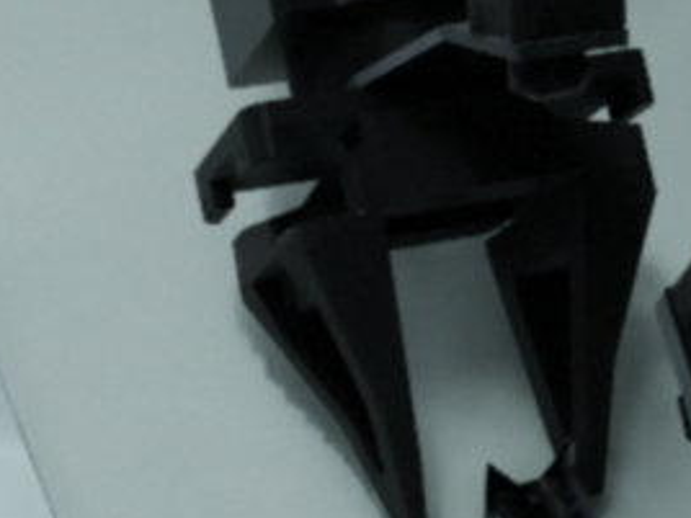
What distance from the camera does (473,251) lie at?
0.542m

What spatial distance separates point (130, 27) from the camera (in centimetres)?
62.2

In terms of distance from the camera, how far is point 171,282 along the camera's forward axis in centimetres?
53.9

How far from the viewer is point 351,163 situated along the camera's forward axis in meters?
0.445

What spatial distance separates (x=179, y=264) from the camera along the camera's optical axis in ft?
1.786

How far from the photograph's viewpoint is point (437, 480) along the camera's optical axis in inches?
19.07

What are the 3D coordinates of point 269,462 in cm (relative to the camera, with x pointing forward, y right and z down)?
(49.1, -2.0, 5.2)

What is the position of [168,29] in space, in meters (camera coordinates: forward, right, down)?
(0.620, -0.057, -0.073)

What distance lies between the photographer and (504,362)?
0.512 meters

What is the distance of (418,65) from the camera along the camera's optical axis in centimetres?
43.5

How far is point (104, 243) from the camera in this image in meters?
0.552

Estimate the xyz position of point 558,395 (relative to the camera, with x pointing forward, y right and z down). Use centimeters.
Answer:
(48.2, 5.3, 3.4)

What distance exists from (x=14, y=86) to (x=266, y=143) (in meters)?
0.193
